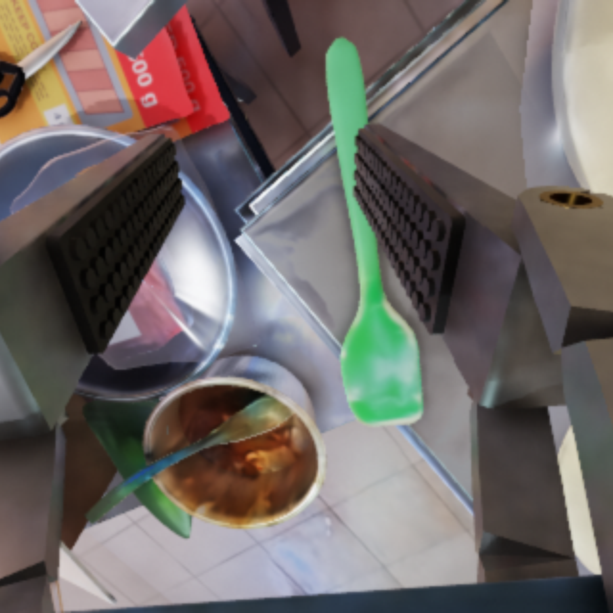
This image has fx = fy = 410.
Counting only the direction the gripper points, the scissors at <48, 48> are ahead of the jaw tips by 0.317m.
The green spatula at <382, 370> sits 0.189m from the gripper's fingertips.
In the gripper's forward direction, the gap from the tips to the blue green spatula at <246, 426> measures 0.205m.
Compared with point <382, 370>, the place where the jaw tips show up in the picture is higher.
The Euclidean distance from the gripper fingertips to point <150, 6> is 0.144m.
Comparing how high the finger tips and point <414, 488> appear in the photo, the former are higher.
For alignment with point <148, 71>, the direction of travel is left.
